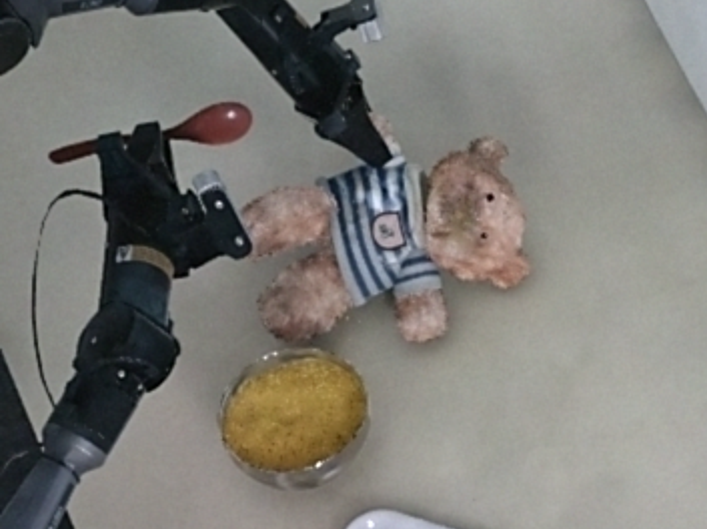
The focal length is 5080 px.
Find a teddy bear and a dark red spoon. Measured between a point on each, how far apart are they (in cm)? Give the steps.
Teddy bear: pixel (411, 219), depth ≈ 467.9 cm
Dark red spoon: pixel (215, 123), depth ≈ 417.9 cm
Offset in the image plane ≈ 14.7 cm
Depth offset = 467.9 - 417.9 = 50.0 cm
Straight-line distance = √(offset in the image plane² + depth offset²) = √(14.7² + 50.0²) = 52.1 cm
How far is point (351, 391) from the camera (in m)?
4.617
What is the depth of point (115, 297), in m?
4.066
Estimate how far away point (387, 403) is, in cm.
467.0
